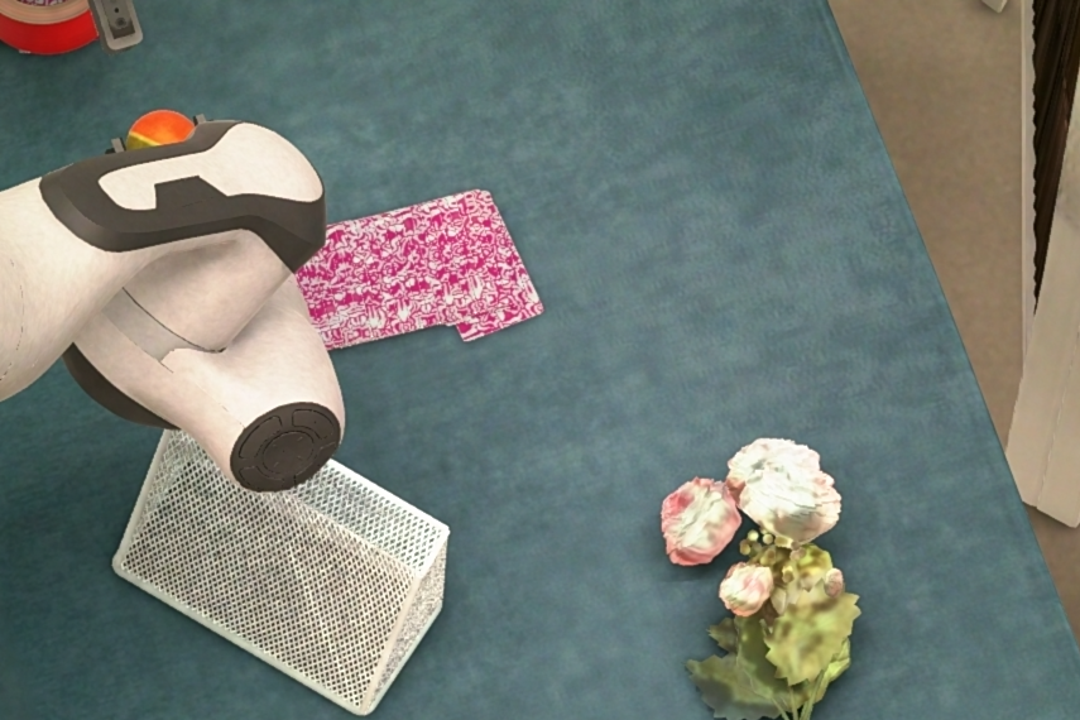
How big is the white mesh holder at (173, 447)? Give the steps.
Actual span ≈ 20.5 cm
Edge pixels: (148, 472), (424, 633)
Span in the image = √((424 - 148)² + (633 - 472)²) = 320 px
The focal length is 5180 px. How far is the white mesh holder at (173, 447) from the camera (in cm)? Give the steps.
Depth = focal length × actual span / span in the image = 5180 × 20.5 / 320 = 331.8 cm
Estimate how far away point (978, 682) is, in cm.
334.8
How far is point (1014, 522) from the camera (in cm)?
339.3
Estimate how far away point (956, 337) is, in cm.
344.6
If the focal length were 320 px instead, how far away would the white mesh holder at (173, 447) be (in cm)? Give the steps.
Depth = focal length × actual span / span in the image = 320 × 20.5 / 320 = 20.5 cm
